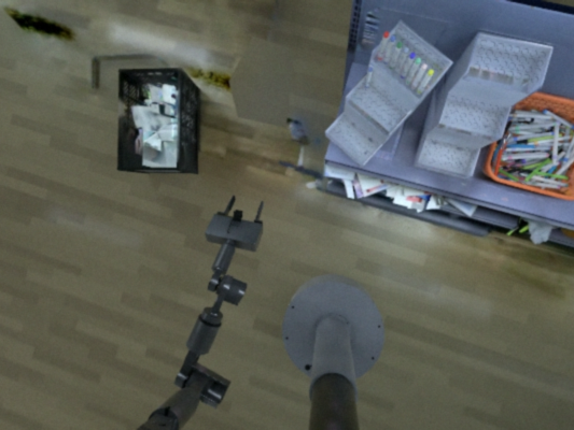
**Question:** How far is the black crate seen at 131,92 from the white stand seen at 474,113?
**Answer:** 5.9 feet

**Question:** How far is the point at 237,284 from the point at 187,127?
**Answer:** 4.1 feet

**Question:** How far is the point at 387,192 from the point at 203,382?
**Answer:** 3.3 feet

